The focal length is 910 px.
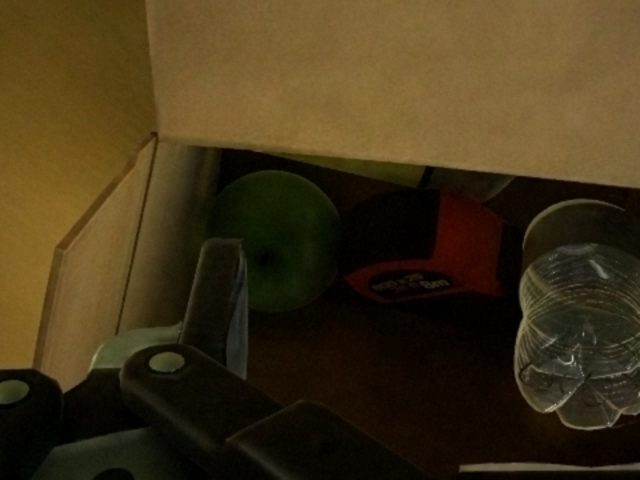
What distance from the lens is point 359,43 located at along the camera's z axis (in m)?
0.238

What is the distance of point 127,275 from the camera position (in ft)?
0.957

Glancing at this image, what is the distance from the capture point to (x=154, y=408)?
108mm

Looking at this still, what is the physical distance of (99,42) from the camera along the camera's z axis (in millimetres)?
491

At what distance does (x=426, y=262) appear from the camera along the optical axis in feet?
1.430

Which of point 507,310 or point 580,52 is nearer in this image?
point 580,52

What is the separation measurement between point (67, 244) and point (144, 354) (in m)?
0.100

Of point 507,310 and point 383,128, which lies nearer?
point 383,128

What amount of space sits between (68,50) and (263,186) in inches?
5.29

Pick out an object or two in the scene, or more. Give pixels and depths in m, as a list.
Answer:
- green apple (270,223): 0.453 m
- orange measuring tape (415,272): 0.447 m
- empty water bottle (579,354): 0.375 m

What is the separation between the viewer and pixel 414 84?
247mm

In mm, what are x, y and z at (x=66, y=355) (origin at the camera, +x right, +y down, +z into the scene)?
(-67, 31, 242)

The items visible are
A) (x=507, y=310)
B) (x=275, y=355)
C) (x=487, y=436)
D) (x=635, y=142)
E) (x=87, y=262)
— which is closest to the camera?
(x=87, y=262)

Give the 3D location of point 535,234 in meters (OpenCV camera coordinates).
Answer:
(0.106, -0.003, 0.442)

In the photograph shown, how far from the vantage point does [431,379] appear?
1.538 ft

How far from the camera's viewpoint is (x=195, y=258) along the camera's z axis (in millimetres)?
480

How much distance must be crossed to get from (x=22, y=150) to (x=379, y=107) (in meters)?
0.323

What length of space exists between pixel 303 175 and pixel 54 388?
0.404 metres
